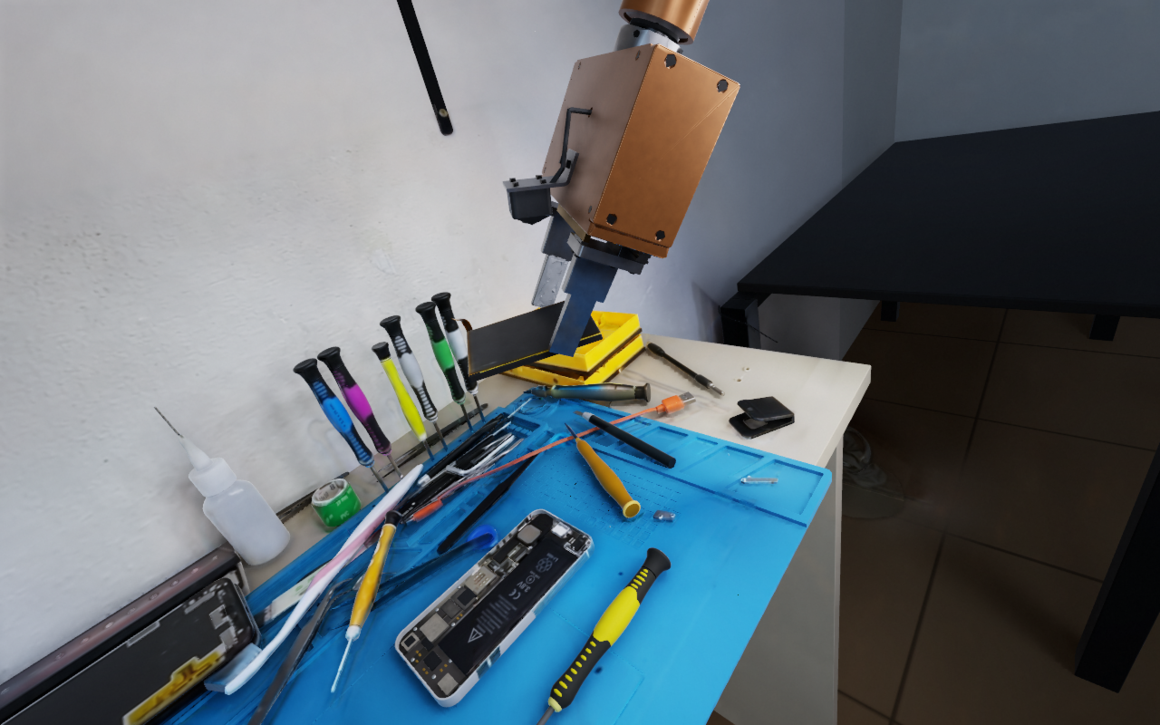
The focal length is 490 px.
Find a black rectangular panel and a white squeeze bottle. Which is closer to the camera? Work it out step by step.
Black rectangular panel: pixel (514, 338), depth ≈ 33.4 cm
White squeeze bottle: pixel (250, 531), depth ≈ 37.6 cm
Compare the depths: 33.4 < 37.6
Closer: black rectangular panel
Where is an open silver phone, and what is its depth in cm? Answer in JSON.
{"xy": [449, 665], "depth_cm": 27.3}
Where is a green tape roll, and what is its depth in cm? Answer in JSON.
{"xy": [333, 507], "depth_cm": 40.2}
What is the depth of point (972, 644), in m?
0.89
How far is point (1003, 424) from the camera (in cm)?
131.5
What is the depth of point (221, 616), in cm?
31.7
